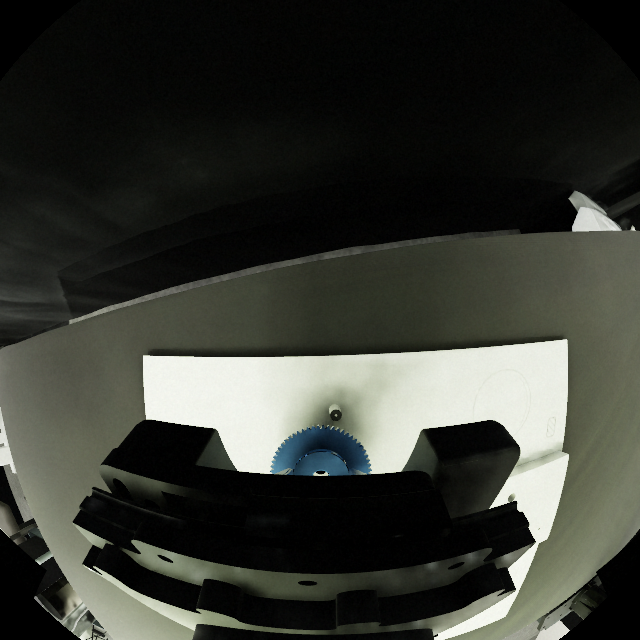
How much farther into the scene does point (312, 382) lie than point (419, 574)? Answer in metres. Roughly is fine. Use a full sentence.

Taking point (419, 574) as the reference, point (312, 382) is farther away by 0.17m.

Report the depth value at point (94, 317). Answer in metres. Roughly is fine. Use a full sentence.

As far as I can tell, point (94, 317) is 0.20m from the camera.

Q: distance between point (312, 382) and point (419, 574)? Answer in metres. Roughly is fine. Tell me briefly.

Straight-line distance, point (312, 382) to point (419, 574): 0.17m.

Give me the range from the camera to point (377, 430). Answer in metres. Roughly is fine. Tell me briefly.

The camera is separated from point (377, 430) by 0.18m.

What's the distance to point (542, 259) from the camera position? Answer in metres. Roughly is fine. Tell me briefly.

The camera is separated from point (542, 259) by 0.21m.

Quick one: depth of point (501, 403)? Answer in metres. Roughly is fine. Tell me briefly.

Point (501, 403) appears at a camera distance of 0.18m.

Please estimate how far point (542, 259) lies from point (99, 382). Answer in metres. Roughly is fine. Tell me briefly.

The 3D distance between point (542, 259) and point (99, 382) comes to 0.44m.

How far from the camera would you say point (99, 382) is? Answer in metres. Roughly is fine. Tell me briefly.

The camera is separated from point (99, 382) by 0.19m.

